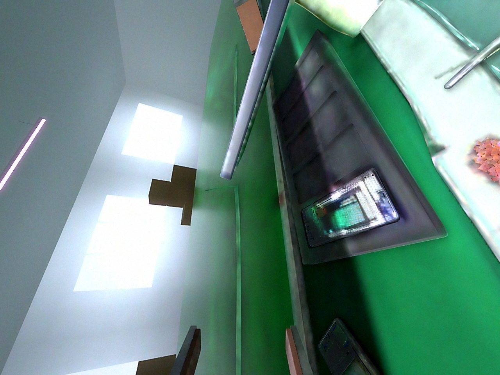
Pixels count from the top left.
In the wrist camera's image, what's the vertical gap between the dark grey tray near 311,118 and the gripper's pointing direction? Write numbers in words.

up twenty-three centimetres

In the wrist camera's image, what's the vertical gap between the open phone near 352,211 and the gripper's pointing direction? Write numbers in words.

up four centimetres

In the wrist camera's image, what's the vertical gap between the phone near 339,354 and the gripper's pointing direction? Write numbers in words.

down nineteen centimetres

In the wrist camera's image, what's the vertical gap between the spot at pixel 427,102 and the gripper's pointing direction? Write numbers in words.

up nineteen centimetres

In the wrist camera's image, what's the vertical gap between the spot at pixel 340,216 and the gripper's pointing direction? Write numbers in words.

up three centimetres

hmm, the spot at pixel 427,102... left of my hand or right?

right

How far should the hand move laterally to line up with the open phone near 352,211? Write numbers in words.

right seventeen centimetres

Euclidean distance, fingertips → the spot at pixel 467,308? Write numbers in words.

twenty-four centimetres

